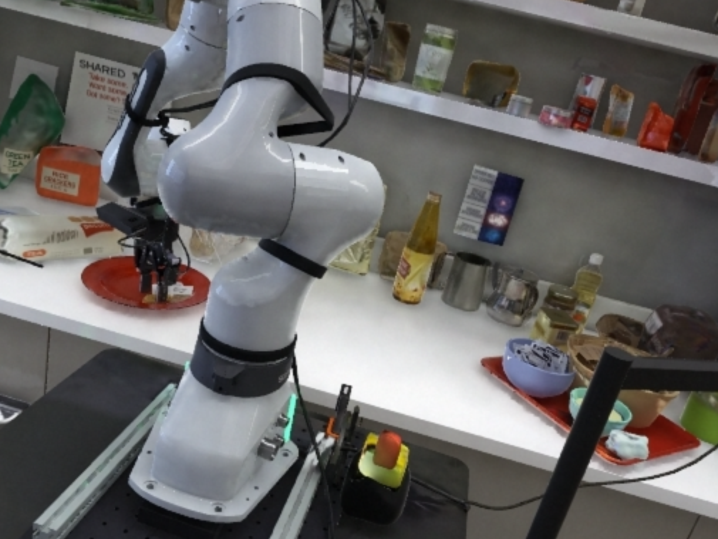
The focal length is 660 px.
Prompt: Tell me the depth offset from the emergency stop button at (393, 455) to the syrup bottle at (413, 262). Tell me briefly.
Response: About 76.5 centimeters.

Prompt: Compute the norm of the vector from the emergency stop button at (393, 455) to the syrup bottle at (413, 262). Tell me briefly.
Response: Best guess: 80.7 centimeters.

Prompt: I need the actual distance from the surface at (344, 243) to the steel pitcher at (464, 285), not the on-screen one. Tell me briefly.
Response: Roughly 91.5 centimeters in a straight line.

Prompt: The steel pitcher at (464, 285) — depth? Tell me briefly.
Response: Approximately 161.9 centimeters.

Prompt: Okay, the surface at (344, 243) versus the surface at (167, 303): which one's closer to the camera? Tell me briefly.
Response: It looks like the surface at (344, 243) is nearer.

